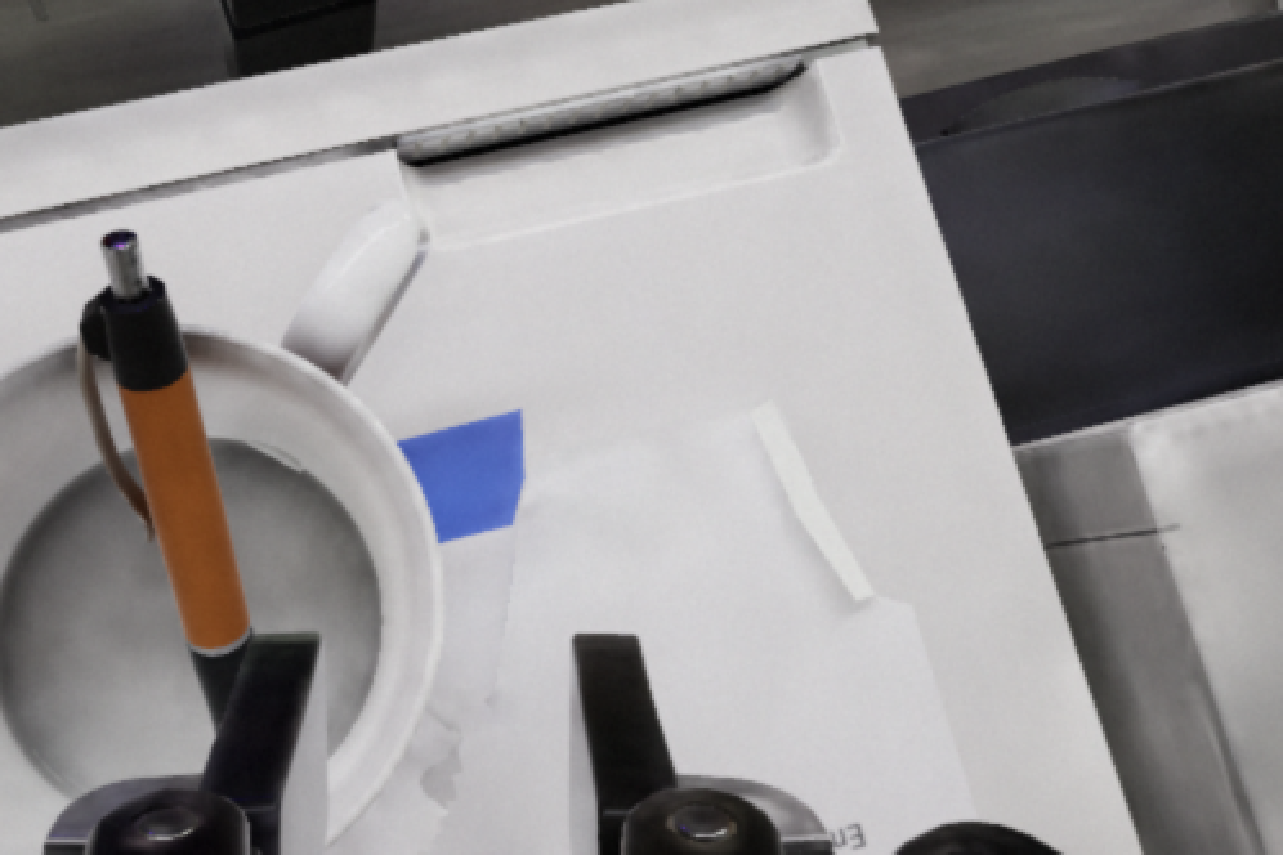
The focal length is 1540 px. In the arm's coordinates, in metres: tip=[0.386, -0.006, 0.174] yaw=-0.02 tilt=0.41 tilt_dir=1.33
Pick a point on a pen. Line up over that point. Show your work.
Pen: pixel (186, 495)
Where the gripper would land: (401, 695)
Error right in the image ≈ -0.036 m
Error up in the image ≈ 0.031 m
Image right, in the arm's axes = (cos(yaw), sin(yaw)) = (cos(-0.02), sin(-0.02)) = (1.000, -0.020)
Image up, in the arm's axes = (-sin(yaw), cos(yaw)) = (0.020, 1.000)
Move = error right * image right + error up * image up = -0.036 * (1.000, -0.020) + 0.031 * (0.020, 1.000) = (-0.035, 0.032) m
New position = tip + move = (0.386, -0.006) + (-0.035, 0.032) = (0.351, 0.026) m
Distance to move = sqrt((-0.035)^2 + 0.032^2) = 0.047 m
Lined up to begin with (within 0.02 m)? 0.047 >= 0.02, so no
